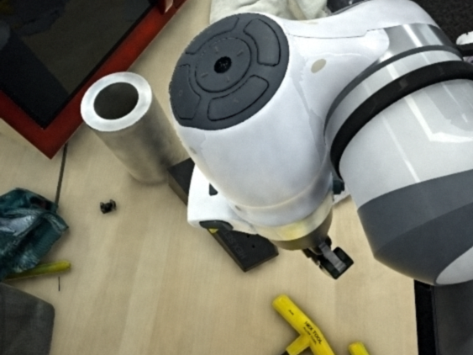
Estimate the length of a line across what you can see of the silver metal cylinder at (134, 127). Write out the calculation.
Physical size: about 9.7 cm
Opposite edges: (110, 150), (160, 105)
Size in the image = sqrt((160 - 110)^2 + (150 - 105)^2) = 67 px
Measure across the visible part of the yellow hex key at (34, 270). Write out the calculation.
Physical size: about 9.8 cm
Opposite edges: (6, 275), (71, 264)
Size in the image = sqrt((71 - 6)^2 + (275 - 264)^2) = 66 px
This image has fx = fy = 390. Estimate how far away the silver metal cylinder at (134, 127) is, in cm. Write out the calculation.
Depth = focal length * physical size / size in the image = 390 * 9.7 / 67 = 56.5 cm
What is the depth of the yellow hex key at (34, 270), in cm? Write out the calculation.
Depth = focal length * physical size / size in the image = 390 * 9.8 / 66 = 57.9 cm
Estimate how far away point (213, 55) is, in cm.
20.4
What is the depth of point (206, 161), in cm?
21.8
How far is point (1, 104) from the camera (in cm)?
54.6
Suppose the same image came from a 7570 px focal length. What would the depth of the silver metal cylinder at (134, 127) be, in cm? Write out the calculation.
Depth = focal length * physical size / size in the image = 7570 * 9.7 / 67 = 1096.0 cm
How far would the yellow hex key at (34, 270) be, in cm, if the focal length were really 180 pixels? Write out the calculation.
Depth = focal length * physical size / size in the image = 180 * 9.8 / 66 = 26.7 cm
